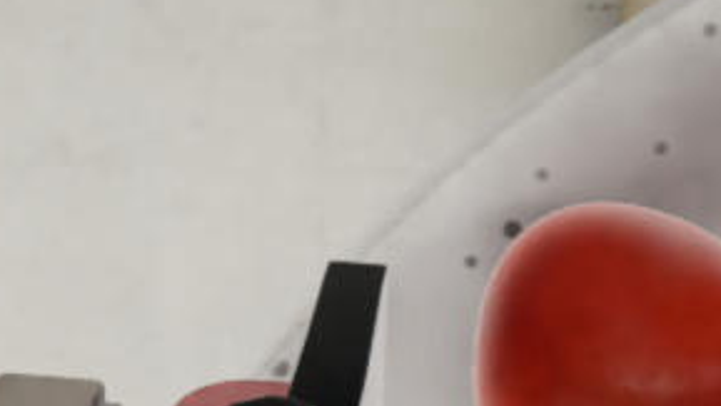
Tell me the distance between the spot at (522, 80) and the red toy fruit located at (649, 362).
[A] 0.612 meters [B] 0.953 meters [C] 1.482 meters
-> A
I want the one farther from the camera, the spot at (585, 285) or the spot at (522, 80).
[A] the spot at (522, 80) [B] the spot at (585, 285)
-> A
Where along the depth axis is the red toy fruit located at (649, 362), counting from the camera?
[A] 0.077 meters [B] 0.152 meters [C] 0.301 meters [D] 0.596 meters
-> B
Find the depth of the spot at (320, 203).
[A] 1.652 meters [B] 0.381 meters [C] 0.794 meters [D] 3.441 meters
-> C
What's the straight distance from the spot at (532, 1) over to the spot at (290, 8)?
[A] 0.140 meters [B] 0.569 meters [C] 0.282 meters
-> A
